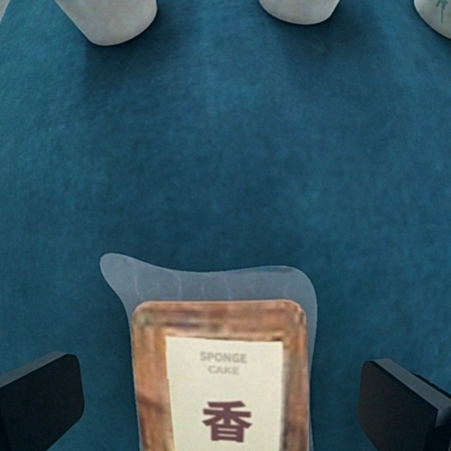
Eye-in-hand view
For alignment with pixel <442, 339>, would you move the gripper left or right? right
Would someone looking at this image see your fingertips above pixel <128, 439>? yes
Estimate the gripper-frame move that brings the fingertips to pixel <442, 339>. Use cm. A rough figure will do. 13 cm to the right, 1 cm down, 6 cm forward
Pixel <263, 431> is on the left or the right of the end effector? right
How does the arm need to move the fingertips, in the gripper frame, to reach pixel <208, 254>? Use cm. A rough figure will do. 1 cm to the left, 4 cm up, 6 cm forward
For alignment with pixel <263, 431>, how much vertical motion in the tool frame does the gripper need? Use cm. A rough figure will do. 3 cm down
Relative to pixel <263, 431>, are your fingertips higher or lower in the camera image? higher
